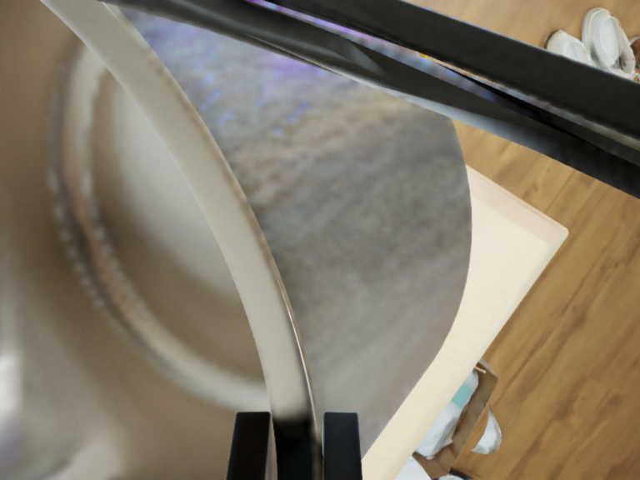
Input: Distance of the surface at (393, 296) from the lens in millimetres? Reply in plain English.
Output: It's 196 millimeters away.
Input: If I'm looking through this camera, how far away is the surface at (593, 367) in millimetres? Reply in plain English.
Output: Looks like 1921 millimeters.
Input: Pick the nearer of the surface at (95, 167) and the surface at (632, 343). Reply in plain English.
Output: I'd say the surface at (95, 167).
Input: From the camera, how far is the surface at (243, 412) in millimetres? Reply in plain English.
Output: Depth: 152 millimeters.
Input: is the camera less than 100 millimeters away from the surface at (67, 427)
(Y/N)
Output: N
